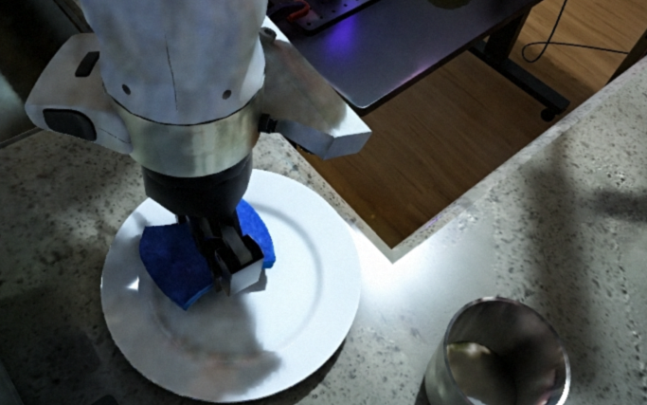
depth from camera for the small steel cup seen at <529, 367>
about 438 mm
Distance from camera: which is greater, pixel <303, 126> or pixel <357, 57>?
pixel <357, 57>
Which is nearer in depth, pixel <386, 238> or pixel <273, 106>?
pixel <273, 106>
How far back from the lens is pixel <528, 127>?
about 1855 mm
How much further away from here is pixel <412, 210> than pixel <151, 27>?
about 1388 mm
